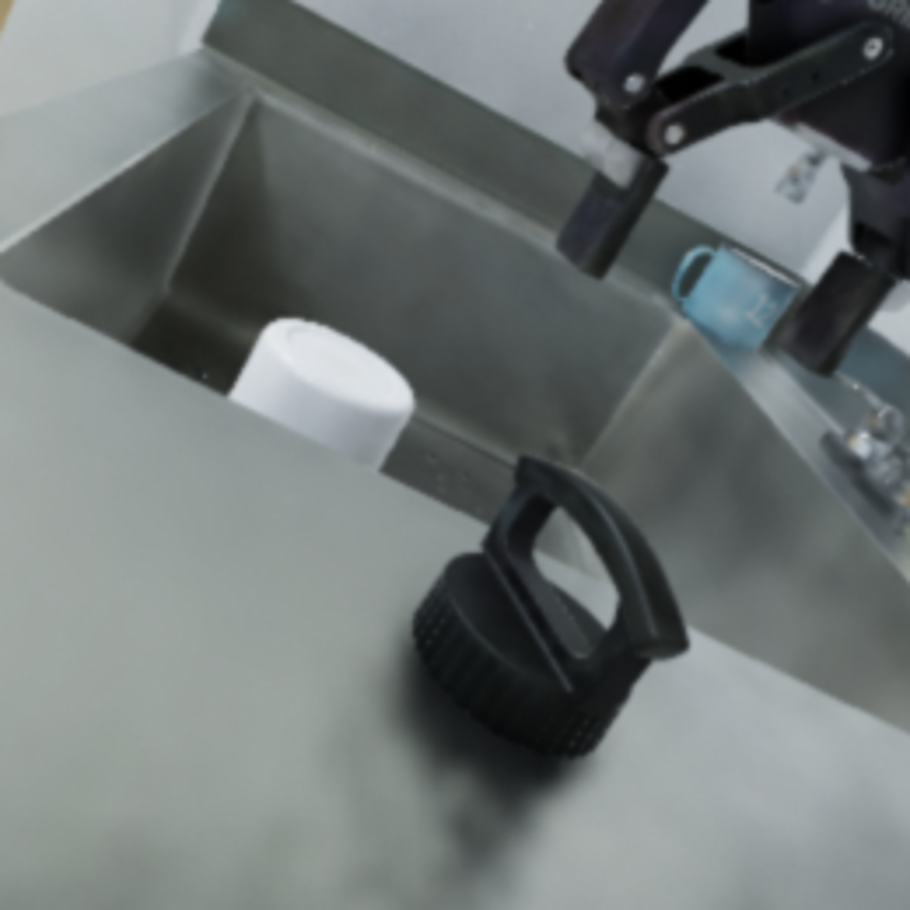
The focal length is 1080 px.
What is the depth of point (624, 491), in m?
1.136
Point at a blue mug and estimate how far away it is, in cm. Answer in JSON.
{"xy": [733, 292], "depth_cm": 118.2}
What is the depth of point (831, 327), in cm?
33.7
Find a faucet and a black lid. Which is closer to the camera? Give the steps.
Faucet: at (894, 502), depth ≈ 79.4 cm
Black lid: at (519, 666), depth ≈ 30.7 cm
Compare the depths: 30.7 < 79.4
Closer: black lid
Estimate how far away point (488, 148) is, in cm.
123.9
